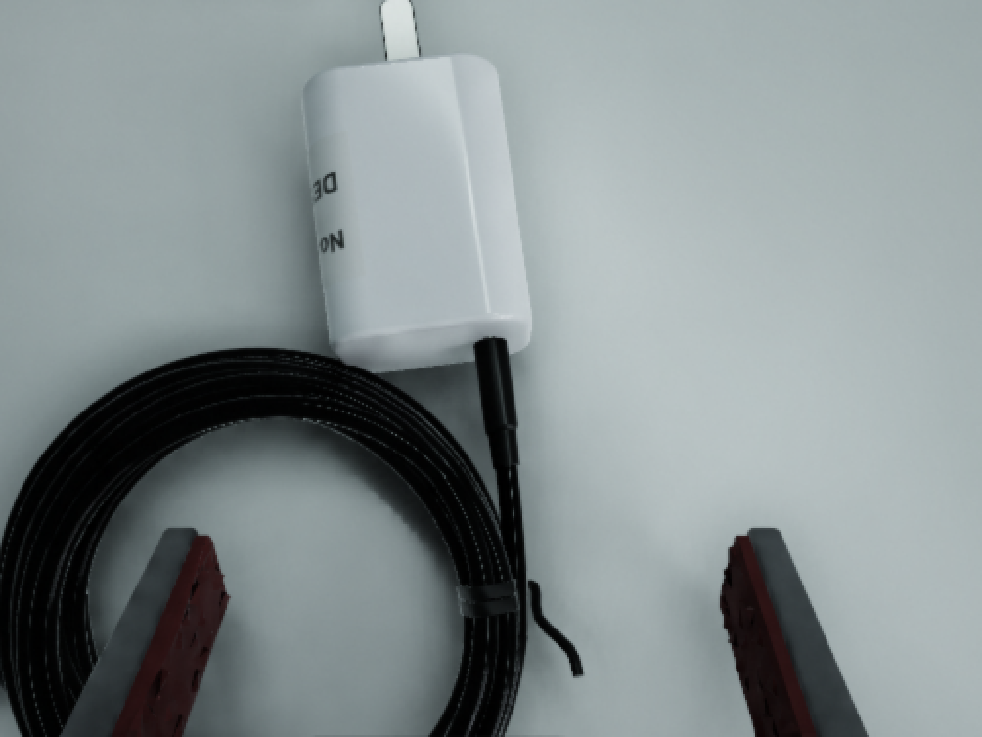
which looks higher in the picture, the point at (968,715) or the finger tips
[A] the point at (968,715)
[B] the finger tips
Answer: [B] the finger tips
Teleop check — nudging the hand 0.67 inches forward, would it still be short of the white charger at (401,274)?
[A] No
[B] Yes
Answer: [B] Yes
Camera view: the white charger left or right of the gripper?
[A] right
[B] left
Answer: [B] left
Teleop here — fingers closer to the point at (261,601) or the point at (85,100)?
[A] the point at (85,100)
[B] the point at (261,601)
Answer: [B] the point at (261,601)
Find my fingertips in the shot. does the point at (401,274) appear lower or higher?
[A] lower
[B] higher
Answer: [B] higher
